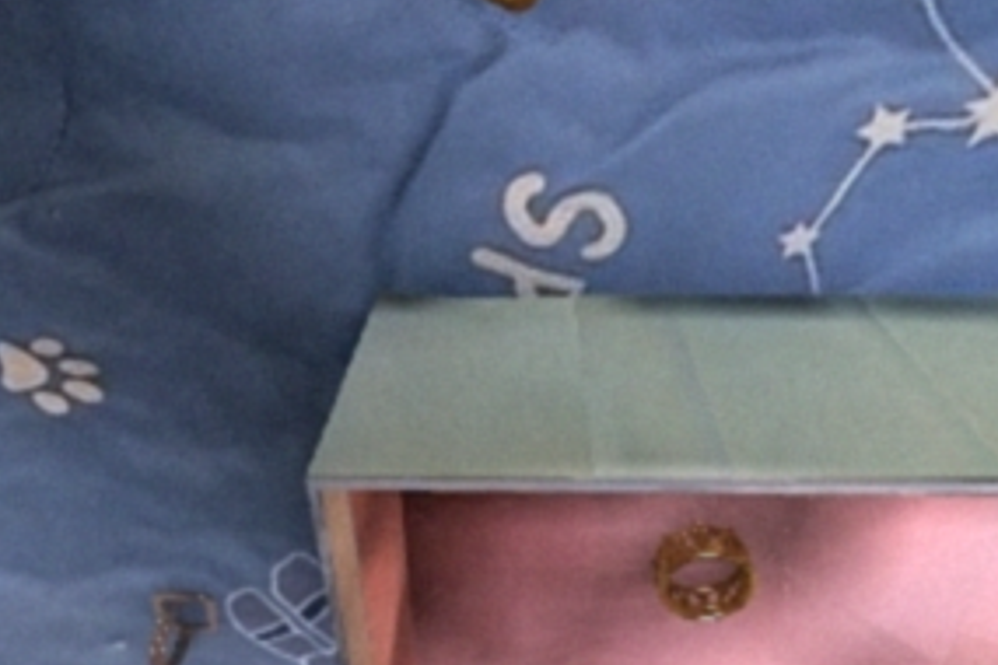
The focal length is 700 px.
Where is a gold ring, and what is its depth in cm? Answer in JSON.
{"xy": [712, 610], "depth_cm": 17.1}
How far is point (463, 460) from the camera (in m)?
0.100
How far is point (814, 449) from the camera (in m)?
0.103
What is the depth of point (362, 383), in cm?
11.6
